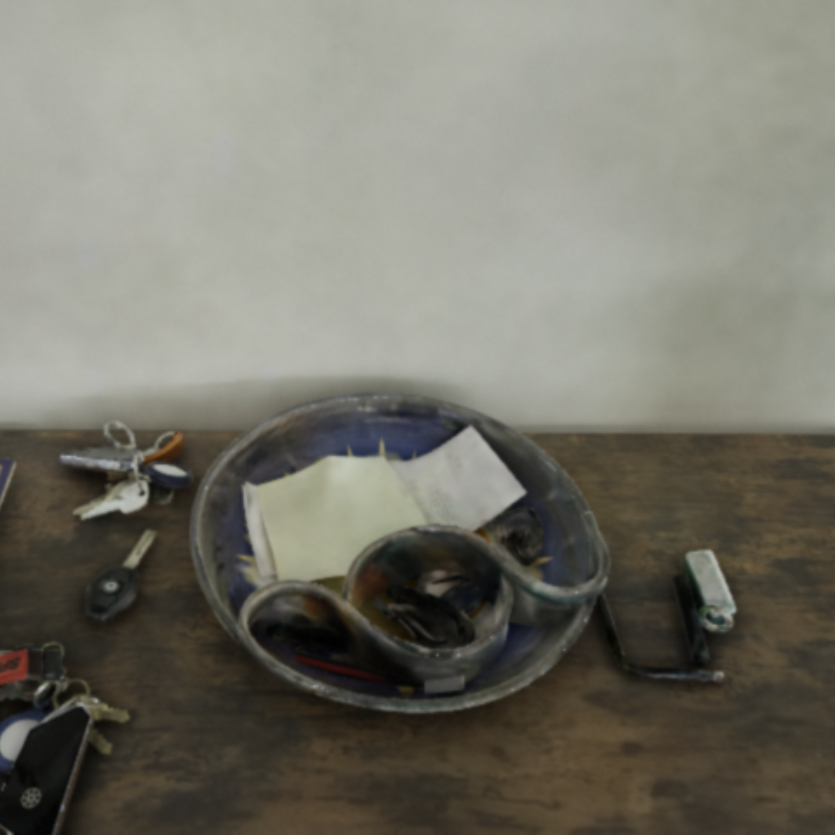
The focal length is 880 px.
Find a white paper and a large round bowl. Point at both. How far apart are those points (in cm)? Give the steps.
White paper: at (437, 477), depth ≈ 66.5 cm
Large round bowl: at (571, 571), depth ≈ 59.2 cm
Offset in the image plane ≈ 10.0 cm
Depth offset = 66.5 − 59.2 = 7.3 cm
Straight-line distance = √(offset in the image plane² + depth offset²) = √(10.0² + 7.3²) = 12.4 cm
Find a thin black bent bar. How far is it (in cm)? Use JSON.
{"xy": [606, 613], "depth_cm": 58.7}
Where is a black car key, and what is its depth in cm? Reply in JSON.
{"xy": [103, 602], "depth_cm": 57.8}
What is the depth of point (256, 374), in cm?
72.2
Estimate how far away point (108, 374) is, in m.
0.720
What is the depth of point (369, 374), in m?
0.724
